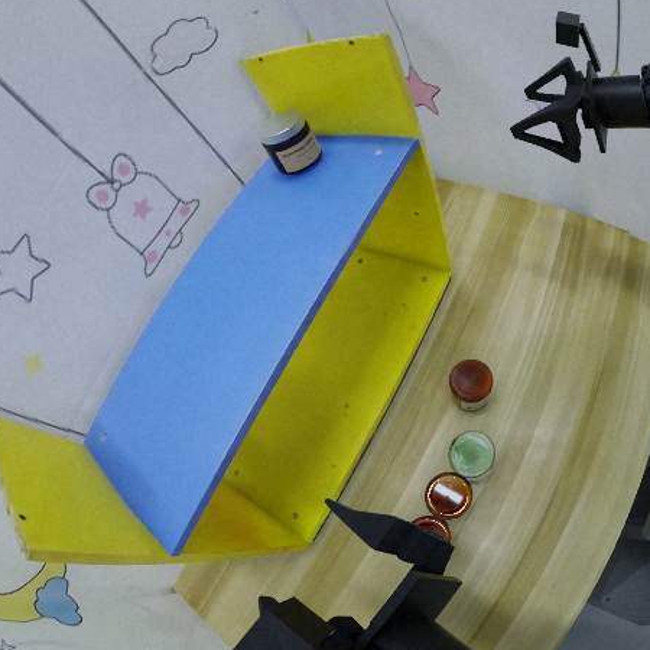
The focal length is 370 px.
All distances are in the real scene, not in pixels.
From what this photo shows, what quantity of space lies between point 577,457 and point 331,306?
0.475m

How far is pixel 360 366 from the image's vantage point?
579 millimetres

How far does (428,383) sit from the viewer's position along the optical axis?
54.8 cm

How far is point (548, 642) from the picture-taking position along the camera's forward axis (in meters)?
0.292

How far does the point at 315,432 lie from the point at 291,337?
28.1 centimetres

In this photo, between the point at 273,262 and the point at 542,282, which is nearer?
the point at 273,262

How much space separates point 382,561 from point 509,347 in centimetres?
37.7

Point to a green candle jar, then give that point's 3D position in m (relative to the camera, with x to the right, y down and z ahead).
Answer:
[475,455], at (0.192, 0.161, 0.413)

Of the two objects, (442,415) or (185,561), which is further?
(442,415)

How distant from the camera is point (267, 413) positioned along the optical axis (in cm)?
60.0

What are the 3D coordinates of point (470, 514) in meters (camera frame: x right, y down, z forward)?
(0.205, 0.258, 0.431)

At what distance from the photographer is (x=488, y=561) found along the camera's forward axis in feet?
1.272

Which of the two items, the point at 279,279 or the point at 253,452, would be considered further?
the point at 253,452

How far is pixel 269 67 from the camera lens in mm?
378

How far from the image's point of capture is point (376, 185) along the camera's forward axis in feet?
1.228

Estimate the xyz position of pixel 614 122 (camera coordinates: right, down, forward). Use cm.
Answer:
(28.9, -21.3, 24.8)

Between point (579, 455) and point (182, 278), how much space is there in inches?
23.12

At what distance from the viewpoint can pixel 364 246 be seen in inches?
27.06
